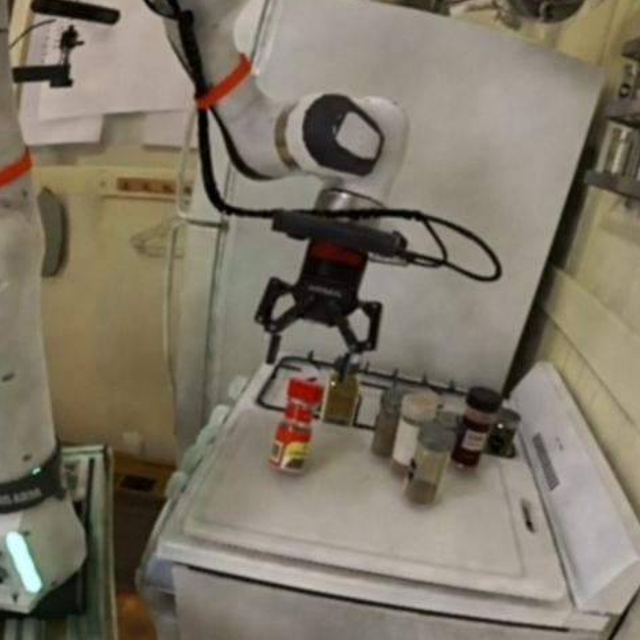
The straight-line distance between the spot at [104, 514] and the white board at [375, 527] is 0.397 m.
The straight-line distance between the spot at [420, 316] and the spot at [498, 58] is 0.554 m.
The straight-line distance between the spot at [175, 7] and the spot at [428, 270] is 0.769 m.
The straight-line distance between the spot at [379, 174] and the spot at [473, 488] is 0.425 m.
